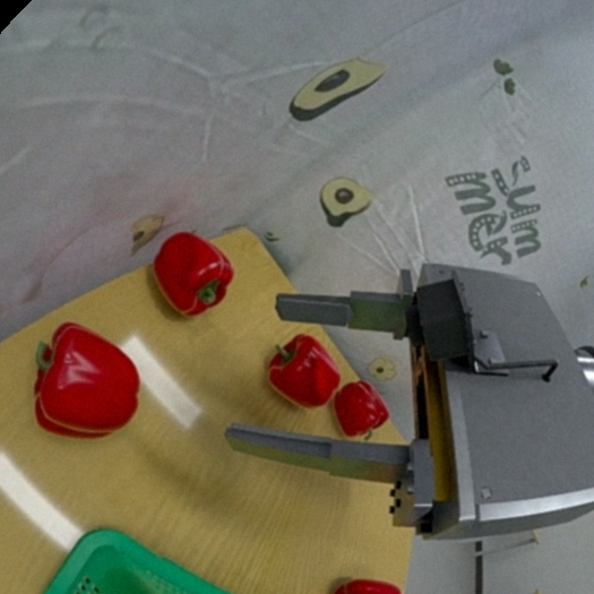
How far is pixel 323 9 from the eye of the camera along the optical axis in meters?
0.12

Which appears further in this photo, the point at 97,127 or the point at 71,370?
the point at 71,370

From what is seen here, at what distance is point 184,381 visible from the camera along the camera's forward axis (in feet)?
0.93

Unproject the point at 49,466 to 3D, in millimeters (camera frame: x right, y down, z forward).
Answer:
(-187, 114, 148)

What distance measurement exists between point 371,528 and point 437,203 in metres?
0.48

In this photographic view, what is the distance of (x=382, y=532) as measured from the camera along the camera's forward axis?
0.36m

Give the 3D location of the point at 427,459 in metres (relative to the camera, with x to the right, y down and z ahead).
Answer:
(0.043, 0.055, 0.087)

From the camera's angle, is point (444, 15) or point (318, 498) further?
point (318, 498)

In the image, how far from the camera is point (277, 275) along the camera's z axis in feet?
1.66

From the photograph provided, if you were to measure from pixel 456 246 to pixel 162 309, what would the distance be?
0.39 metres

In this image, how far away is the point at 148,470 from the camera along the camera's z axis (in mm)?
207

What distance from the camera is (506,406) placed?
95 millimetres

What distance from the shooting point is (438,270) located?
172 millimetres

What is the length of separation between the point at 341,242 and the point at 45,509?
0.48 meters

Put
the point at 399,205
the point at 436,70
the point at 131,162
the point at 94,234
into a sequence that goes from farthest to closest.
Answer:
the point at 399,205 → the point at 436,70 → the point at 94,234 → the point at 131,162

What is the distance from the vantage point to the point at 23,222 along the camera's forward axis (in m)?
0.12

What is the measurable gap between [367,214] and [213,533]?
44.0 cm
